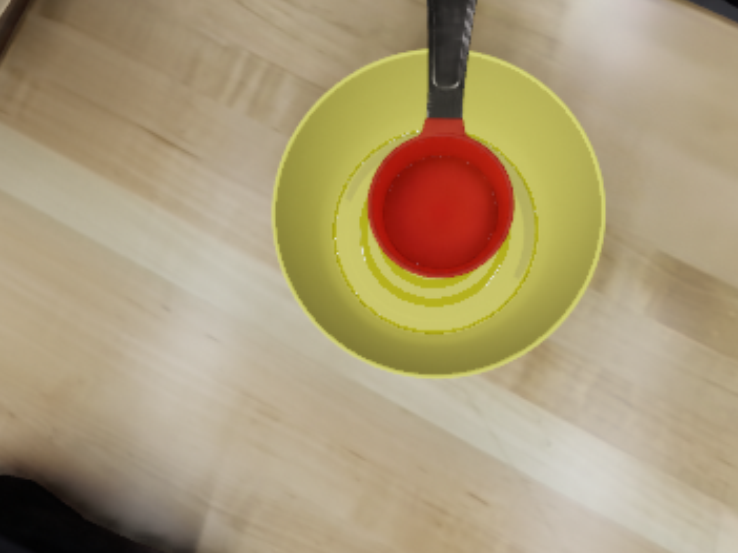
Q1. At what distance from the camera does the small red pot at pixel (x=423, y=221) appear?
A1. Depth: 0.303 m.

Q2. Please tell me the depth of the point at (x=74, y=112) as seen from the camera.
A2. The camera is 0.335 m from the point at (x=74, y=112).

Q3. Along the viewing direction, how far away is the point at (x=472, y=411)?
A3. About 0.307 m from the camera.

